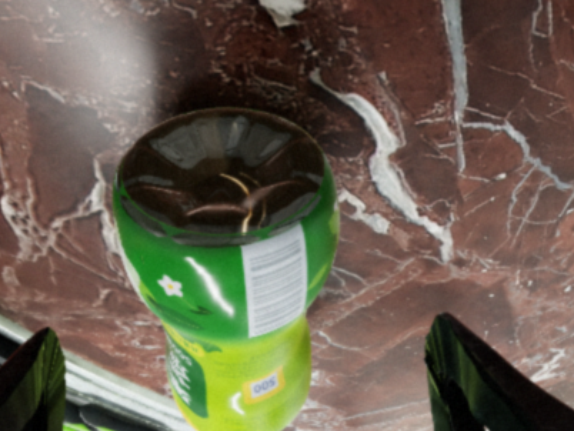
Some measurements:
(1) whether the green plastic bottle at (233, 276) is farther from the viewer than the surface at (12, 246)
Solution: no
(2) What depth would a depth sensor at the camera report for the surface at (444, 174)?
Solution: around 176mm
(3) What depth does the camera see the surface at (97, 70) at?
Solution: around 130mm
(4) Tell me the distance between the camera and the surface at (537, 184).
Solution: around 185mm
